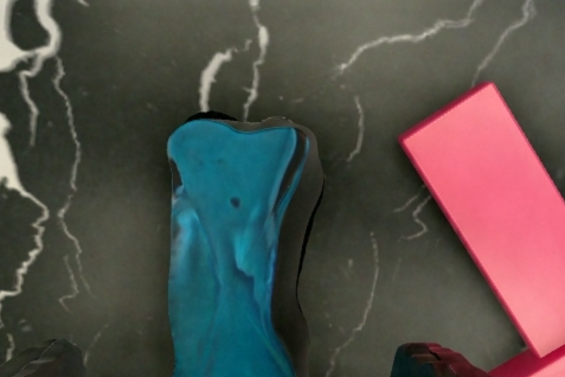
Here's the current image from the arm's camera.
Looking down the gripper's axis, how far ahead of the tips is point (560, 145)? Roughly 0.063 metres.
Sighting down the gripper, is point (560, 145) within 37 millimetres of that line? No.
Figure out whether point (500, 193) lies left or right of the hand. Right.
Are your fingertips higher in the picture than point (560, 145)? No.
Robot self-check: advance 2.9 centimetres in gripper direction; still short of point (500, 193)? Yes.
